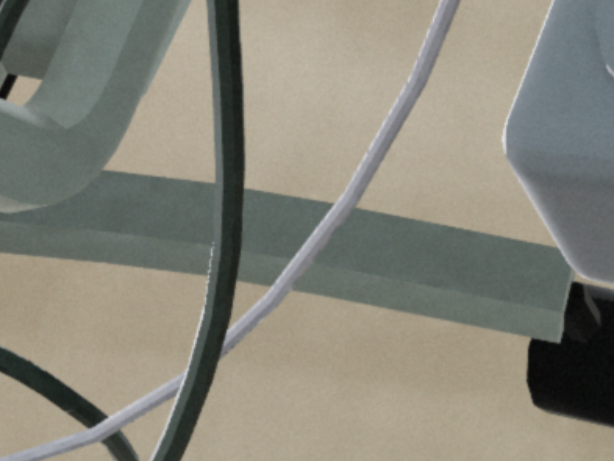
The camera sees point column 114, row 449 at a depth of 604 mm.
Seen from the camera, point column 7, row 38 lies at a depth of 619 mm.
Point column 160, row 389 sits 533 mm from the camera.
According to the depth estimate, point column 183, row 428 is 499 mm from the camera.
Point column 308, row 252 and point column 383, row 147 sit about 27 mm from each other.
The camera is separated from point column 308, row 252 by 502 mm.
